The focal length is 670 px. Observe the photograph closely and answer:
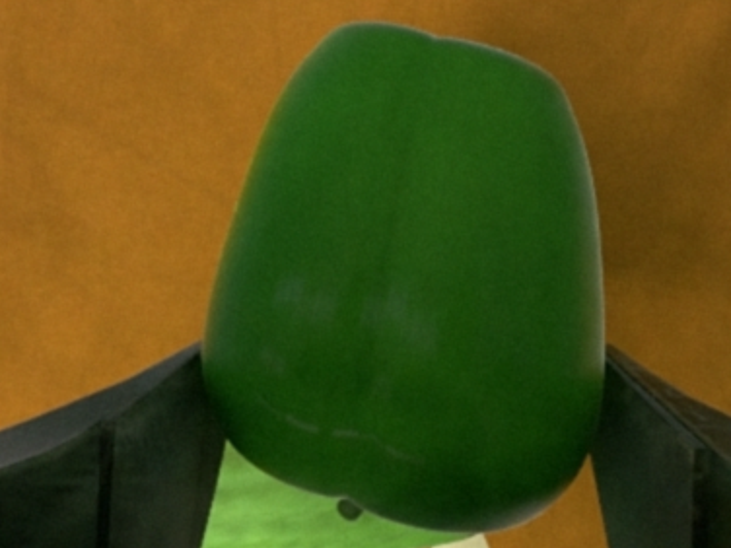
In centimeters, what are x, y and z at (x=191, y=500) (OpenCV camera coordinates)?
(-3.3, 4.4, 13.1)

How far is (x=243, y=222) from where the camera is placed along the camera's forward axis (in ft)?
0.40

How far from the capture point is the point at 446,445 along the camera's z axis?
103mm

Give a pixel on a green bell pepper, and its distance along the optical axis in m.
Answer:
(448, 239), 0.104 m

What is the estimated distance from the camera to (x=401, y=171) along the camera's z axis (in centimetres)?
10.9

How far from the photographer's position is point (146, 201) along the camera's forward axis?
0.806 feet

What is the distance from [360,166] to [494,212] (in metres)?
0.02

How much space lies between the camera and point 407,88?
112mm

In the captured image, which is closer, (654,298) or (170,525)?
(170,525)

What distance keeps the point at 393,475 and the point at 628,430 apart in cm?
4.3

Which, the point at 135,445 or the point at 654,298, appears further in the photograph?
the point at 654,298

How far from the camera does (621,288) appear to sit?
0.21 metres

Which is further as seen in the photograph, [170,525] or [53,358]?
[53,358]

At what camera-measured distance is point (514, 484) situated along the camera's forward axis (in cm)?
10.5

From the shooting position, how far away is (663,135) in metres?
0.20

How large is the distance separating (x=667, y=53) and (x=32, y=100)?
217 mm

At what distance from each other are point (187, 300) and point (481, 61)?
16.5 centimetres

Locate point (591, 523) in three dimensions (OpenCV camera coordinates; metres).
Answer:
(0.078, 0.086, 0.220)
